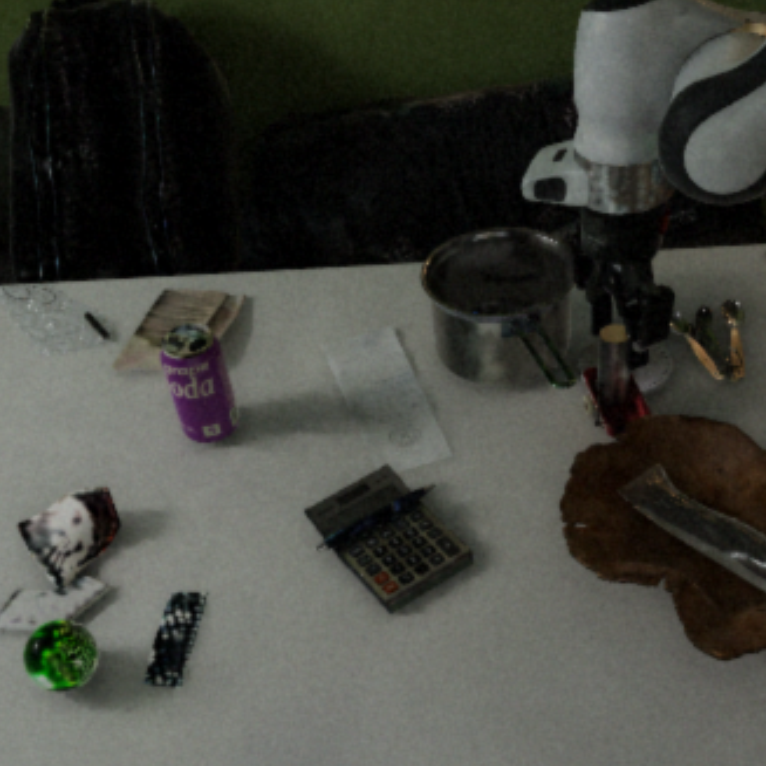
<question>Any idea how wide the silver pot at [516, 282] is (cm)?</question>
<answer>Maybe 15.1 cm.</answer>
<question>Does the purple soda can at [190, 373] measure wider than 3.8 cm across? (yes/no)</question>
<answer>yes</answer>
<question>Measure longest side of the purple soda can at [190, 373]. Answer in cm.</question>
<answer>That's around 12.7 cm.</answer>
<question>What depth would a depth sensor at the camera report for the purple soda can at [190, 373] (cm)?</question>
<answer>I'd estimate 112.7 cm.</answer>
